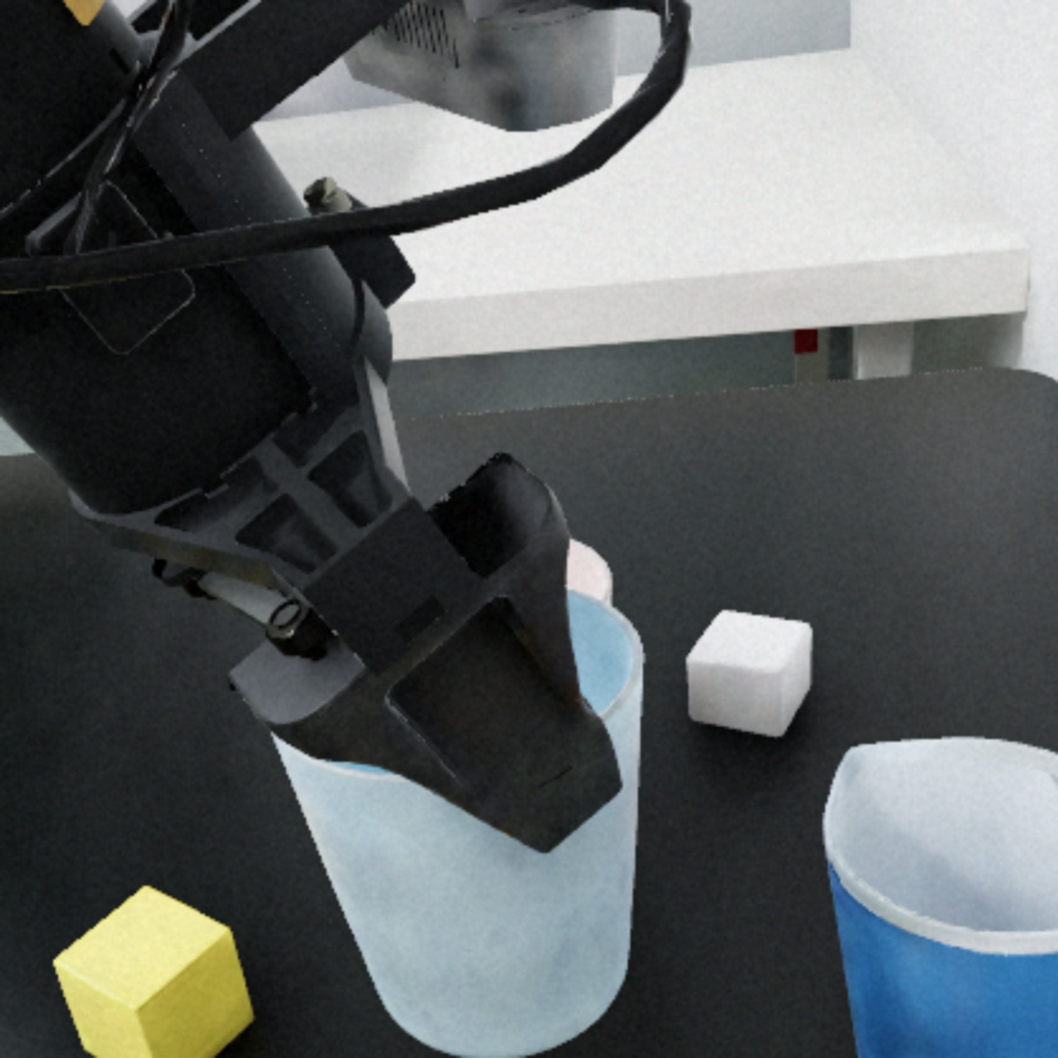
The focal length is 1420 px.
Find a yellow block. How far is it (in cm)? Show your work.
Pixel: (163, 1013)
Opposite edges: (96, 924), (217, 1053)
Span in pixels = sqrt((217 - 96)^2 + (1053 - 924)^2) = 177 px
Real span: about 4.8 cm
Depth = focal length * real span / span in pixels = 1420 * 4.8 / 177 = 38.5 cm
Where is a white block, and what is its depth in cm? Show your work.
Pixel: (740, 646)
Opposite edges: (739, 728), (757, 615)
Span in pixels = sqrt((757 - 739)^2 + (728 - 615)^2) = 114 px
Real span: about 4.0 cm
Depth = focal length * real span / span in pixels = 1420 * 4.0 / 114 = 49.8 cm
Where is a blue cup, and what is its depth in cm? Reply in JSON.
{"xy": [990, 902], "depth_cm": 27.1}
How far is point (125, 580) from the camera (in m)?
0.641
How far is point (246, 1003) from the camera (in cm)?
39.1
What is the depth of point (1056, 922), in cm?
26.2
